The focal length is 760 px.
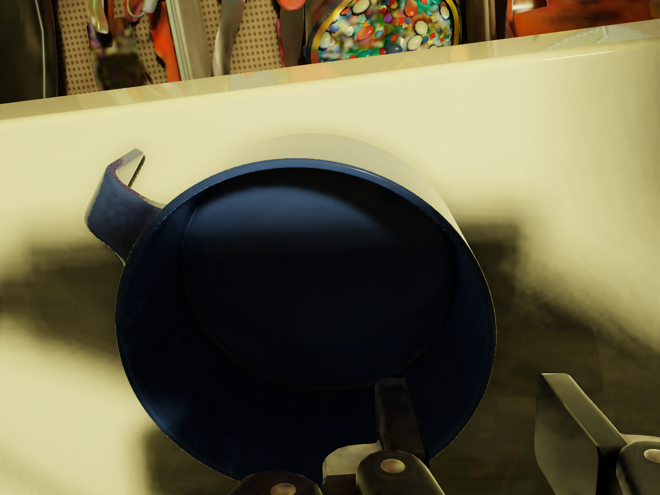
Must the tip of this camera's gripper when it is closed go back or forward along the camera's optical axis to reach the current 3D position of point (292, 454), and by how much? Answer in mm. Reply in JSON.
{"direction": "forward", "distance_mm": 73}

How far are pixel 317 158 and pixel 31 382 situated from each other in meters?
0.162

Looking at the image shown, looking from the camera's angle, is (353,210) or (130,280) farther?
(353,210)

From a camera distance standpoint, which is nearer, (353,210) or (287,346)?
(353,210)

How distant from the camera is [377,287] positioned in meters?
0.257

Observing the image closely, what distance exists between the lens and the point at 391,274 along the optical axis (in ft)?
0.835

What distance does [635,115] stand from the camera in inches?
9.18

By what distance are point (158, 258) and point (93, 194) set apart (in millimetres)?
30

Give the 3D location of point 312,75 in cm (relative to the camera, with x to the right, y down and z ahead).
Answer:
(-0.6, -5.6, 24.7)

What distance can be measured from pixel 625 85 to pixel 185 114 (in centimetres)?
13.6

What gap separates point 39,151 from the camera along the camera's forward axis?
25.2 cm

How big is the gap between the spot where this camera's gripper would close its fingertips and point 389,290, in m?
0.087

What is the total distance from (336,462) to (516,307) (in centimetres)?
13.8

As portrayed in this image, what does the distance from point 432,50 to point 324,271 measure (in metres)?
0.083

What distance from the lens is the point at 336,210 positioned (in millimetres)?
247

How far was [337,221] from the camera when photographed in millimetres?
249

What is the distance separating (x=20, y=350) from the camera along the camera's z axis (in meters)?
0.283

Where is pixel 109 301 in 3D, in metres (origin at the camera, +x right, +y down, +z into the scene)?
(-0.079, 0.019, 0.272)

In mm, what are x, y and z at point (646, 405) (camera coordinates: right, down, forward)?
(114, 56, 272)

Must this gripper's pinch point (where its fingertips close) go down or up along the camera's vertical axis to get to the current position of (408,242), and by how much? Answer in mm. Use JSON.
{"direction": "up", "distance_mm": 40}

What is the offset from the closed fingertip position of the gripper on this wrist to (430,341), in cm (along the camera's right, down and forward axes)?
(0.3, -0.6, 8.8)

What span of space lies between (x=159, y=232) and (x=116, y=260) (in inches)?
2.29

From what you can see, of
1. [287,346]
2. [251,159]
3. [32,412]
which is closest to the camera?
[251,159]

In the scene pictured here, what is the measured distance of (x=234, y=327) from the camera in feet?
0.875

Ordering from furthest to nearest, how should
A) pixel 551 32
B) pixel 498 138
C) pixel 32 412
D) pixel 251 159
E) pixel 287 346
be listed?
1. pixel 551 32
2. pixel 32 412
3. pixel 287 346
4. pixel 498 138
5. pixel 251 159

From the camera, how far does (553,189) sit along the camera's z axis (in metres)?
0.244
